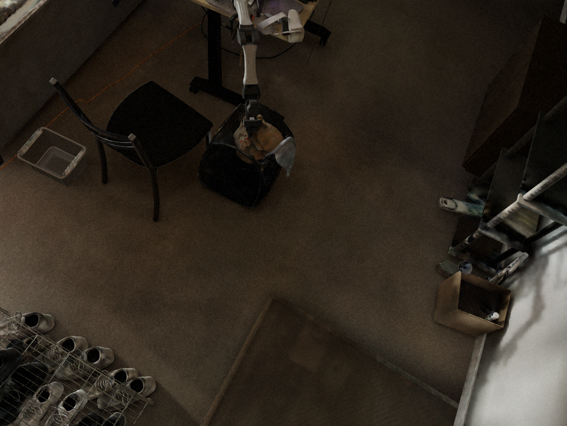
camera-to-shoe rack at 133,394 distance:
1.8 meters
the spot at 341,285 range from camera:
2.7 meters
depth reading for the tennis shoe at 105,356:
2.3 meters
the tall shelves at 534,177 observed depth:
2.3 meters
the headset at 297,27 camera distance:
2.3 meters
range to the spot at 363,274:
2.8 meters
